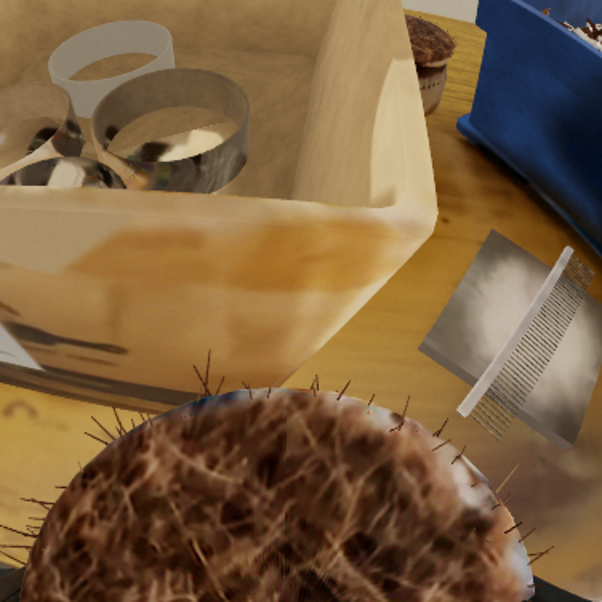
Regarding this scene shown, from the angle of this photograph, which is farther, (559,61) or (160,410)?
(559,61)

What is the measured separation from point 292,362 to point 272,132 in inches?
6.60

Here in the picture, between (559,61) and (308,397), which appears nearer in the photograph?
(308,397)

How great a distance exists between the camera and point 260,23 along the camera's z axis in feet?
0.91

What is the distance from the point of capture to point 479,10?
24.9 cm

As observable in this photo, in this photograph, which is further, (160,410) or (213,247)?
(160,410)

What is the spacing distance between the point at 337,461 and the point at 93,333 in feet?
0.29

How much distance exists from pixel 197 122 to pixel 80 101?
76 mm

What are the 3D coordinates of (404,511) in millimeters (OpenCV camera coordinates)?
(17, 34, 67)

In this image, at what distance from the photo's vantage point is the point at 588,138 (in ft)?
0.82

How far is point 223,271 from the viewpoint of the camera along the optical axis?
9.1 cm

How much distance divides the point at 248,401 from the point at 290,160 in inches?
7.45

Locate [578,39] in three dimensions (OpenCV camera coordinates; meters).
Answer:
(0.172, -0.152, 0.208)

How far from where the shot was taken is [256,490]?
0.07 meters

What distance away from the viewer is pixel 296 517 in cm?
6.5

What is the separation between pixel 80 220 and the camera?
0.252 feet

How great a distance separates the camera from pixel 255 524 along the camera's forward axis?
64mm
